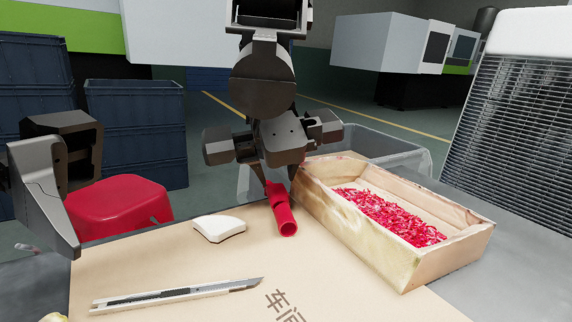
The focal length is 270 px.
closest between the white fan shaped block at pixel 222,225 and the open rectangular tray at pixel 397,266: The open rectangular tray
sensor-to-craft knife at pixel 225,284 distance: 275 millimeters
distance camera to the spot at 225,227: 347 millimeters
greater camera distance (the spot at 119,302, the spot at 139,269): The spot at 139,269
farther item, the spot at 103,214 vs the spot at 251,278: The spot at 103,214
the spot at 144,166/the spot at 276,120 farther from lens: The spot at 144,166
